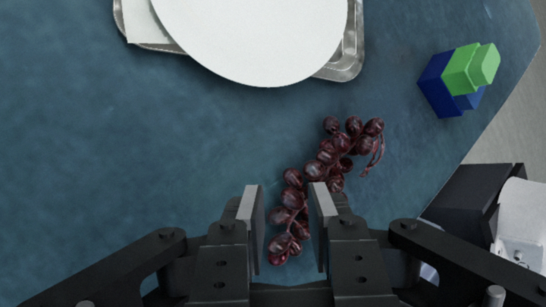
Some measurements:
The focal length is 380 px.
The TCP, moving up or down in the tool frame to center on the blue toy block near (442,107), needs to go 0.2 cm up.
Relative to the jaws, the side-to-side position of the blue toy block near (442,107) is 20.9 cm right.
Depth aside, aligning with the spot at (385,219) needs a move of 12.0 cm right and 11.9 cm down.
The z-distance from the camera to the blue toy block near (442,107) is 45.5 cm.
